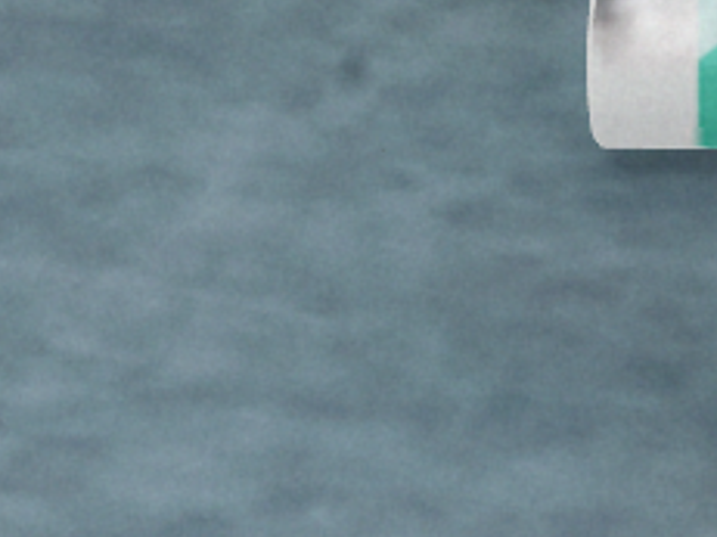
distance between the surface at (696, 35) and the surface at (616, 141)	0.8 inches
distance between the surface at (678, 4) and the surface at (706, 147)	0.9 inches
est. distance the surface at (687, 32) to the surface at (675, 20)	0.1 inches
